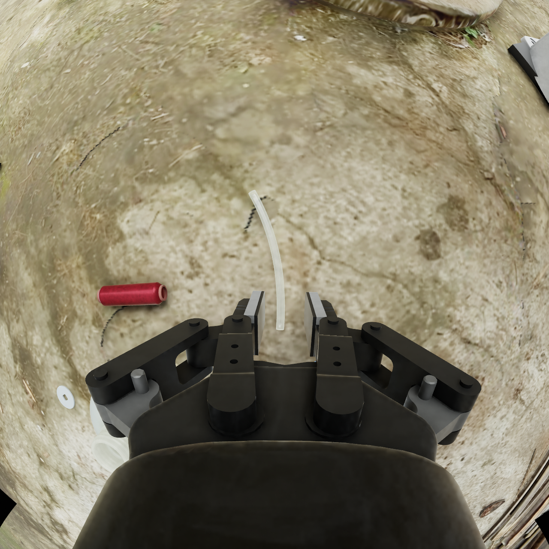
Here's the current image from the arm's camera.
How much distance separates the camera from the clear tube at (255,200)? Close to 17 cm.
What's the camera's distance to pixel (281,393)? That's 7 cm.
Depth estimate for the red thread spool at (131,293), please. Approximately 17 cm.
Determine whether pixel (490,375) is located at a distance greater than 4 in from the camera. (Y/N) Y.
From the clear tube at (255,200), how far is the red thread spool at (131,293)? Just about 11 cm.
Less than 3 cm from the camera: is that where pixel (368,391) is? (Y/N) N.
